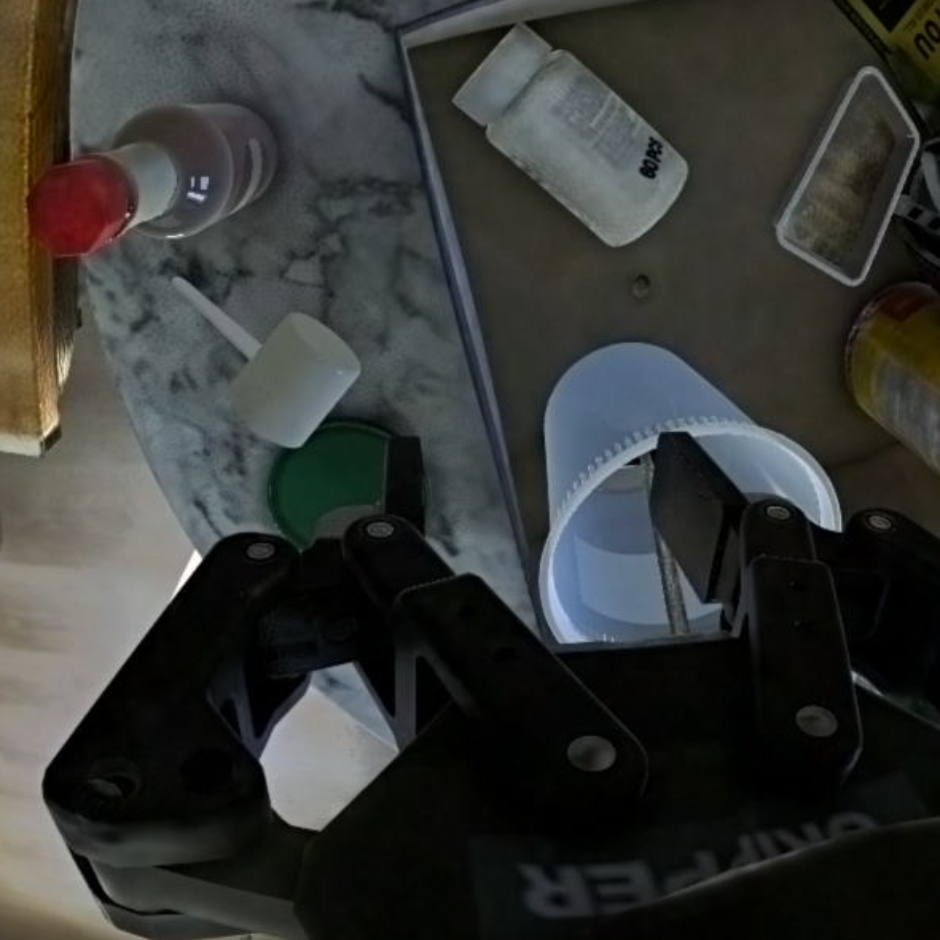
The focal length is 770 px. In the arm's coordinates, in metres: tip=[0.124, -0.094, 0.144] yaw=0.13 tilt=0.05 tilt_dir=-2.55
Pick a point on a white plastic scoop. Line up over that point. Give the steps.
White plastic scoop: at (285, 397)
Where the gripper would land: (477, 265)
Gap right in the image ~ -0.087 m
Gap up in the image ~ -0.050 m
Image right, in the arm's axes = (cos(yaw), sin(yaw)) = (cos(0.13), sin(0.13)) = (0.992, 0.130)
Image up, in the arm's axes = (-sin(yaw), cos(yaw)) = (-0.130, 0.992)
Move = gap right * image right + gap up * image up = -0.087 * (0.992, 0.130) + (-0.050) * (-0.130, 0.992) = (-0.080, -0.061) m
New position = tip + move = (0.124, -0.094) + (-0.080, -0.061) = (0.044, -0.155) m
Distance to move = sqrt((-0.080)**2 + (-0.061)**2) = 0.101 m
Lined up before the move (within 0.02 m)? 0.101 >= 0.02, so no
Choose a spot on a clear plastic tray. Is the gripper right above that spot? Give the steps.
Clear plastic tray: at (873, 148)
Where the gripper would land: (477, 265)
Gap right in the image ~ 0.203 m
Gap up in the image ~ 0.071 m
Image right, in the arm's axes = (cos(yaw), sin(yaw)) = (cos(0.13), sin(0.13)) = (0.992, 0.130)
Image up, in the arm's axes = (-sin(yaw), cos(yaw)) = (-0.130, 0.992)
Move = gap right * image right + gap up * image up = 0.203 * (0.992, 0.130) + 0.071 * (-0.130, 0.992) = (0.192, 0.097) m
New position = tip + move = (0.124, -0.094) + (0.192, 0.097) = (0.316, 0.003) m
Distance to move = sqrt(0.192**2 + 0.097**2) = 0.215 m
Lined up (within 0.02 m)? 0.215 >= 0.02, so no
